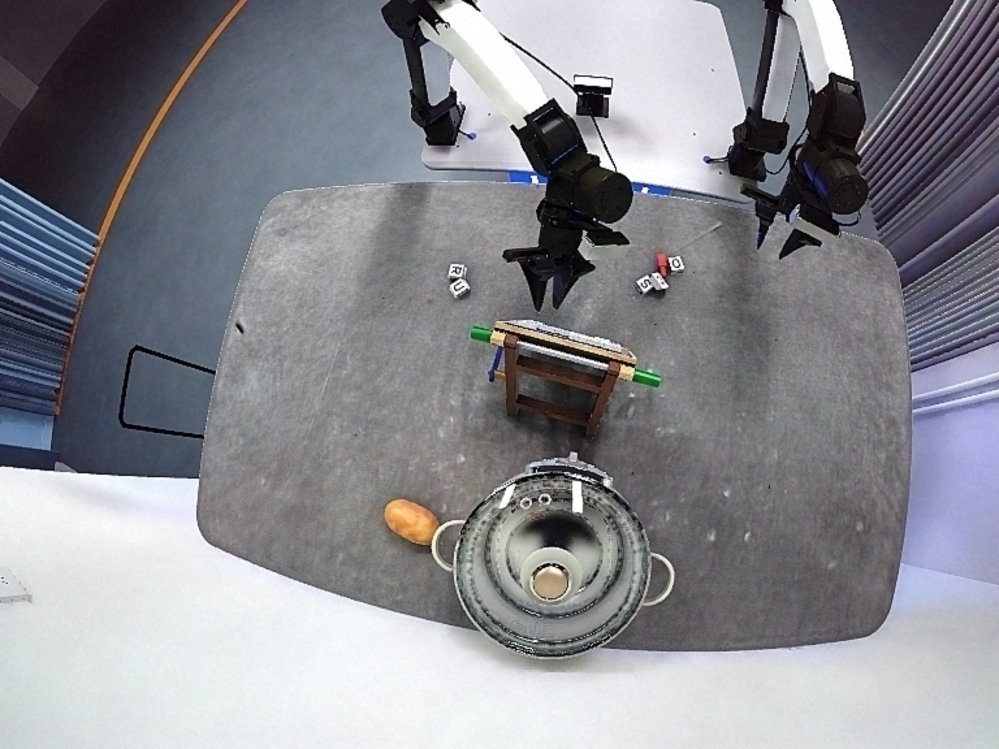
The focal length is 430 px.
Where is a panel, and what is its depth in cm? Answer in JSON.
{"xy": [609, 349], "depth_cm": 50.6}
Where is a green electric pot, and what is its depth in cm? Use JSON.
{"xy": [592, 472], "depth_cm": 51.0}
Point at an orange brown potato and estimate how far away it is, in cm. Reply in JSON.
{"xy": [405, 523], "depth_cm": 58.8}
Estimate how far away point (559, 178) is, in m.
0.479
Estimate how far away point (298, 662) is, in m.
0.392
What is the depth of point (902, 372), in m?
0.565
